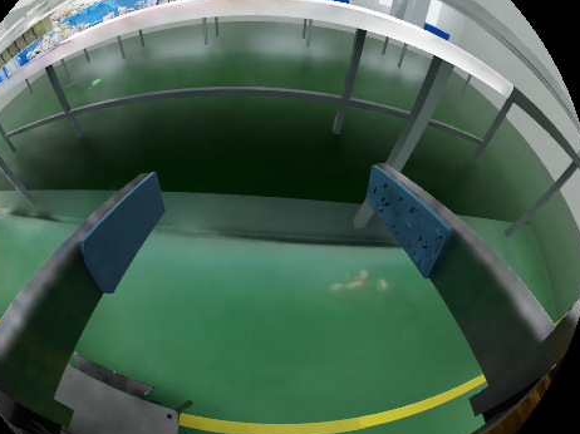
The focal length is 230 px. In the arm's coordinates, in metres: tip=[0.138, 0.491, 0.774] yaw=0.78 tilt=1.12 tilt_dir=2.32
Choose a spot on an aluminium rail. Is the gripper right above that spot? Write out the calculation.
Aluminium rail: at (413, 14)
Where the gripper would land: (258, 332)
Gap right in the image ≈ 0.265 m
Gap up in the image ≈ 0.347 m
Image right, in the arm's axes = (cos(yaw), sin(yaw)) = (cos(0.78), sin(0.78)) = (0.711, 0.703)
Image up, in the arm's axes = (-sin(yaw), cos(yaw)) = (-0.703, 0.711)
Move = gap right × image right + gap up × image up = 0.265 × (0.711, 0.703) + 0.347 × (-0.703, 0.711) = (-0.056, 0.433) m
New position = tip + move = (0.138, 0.491) + (-0.056, 0.433) = (0.082, 0.924) m
Length of the move = √((-0.056)² + 0.433²) = 0.437 m
Lined up (within 0.02 m)? 0.437 ≥ 0.02, so no
